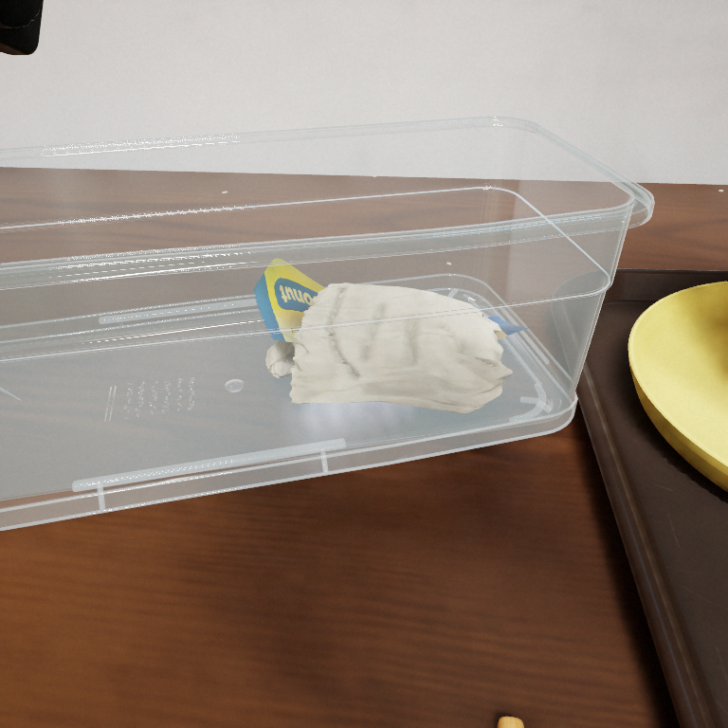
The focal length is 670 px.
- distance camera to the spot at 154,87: 555 millimeters
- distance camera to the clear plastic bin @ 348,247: 211 millimeters
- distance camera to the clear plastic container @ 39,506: 247 millimeters
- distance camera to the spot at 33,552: 243 millimeters
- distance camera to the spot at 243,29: 524 millimeters
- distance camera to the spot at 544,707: 194 millimeters
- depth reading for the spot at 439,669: 204 millimeters
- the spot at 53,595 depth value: 227 millimeters
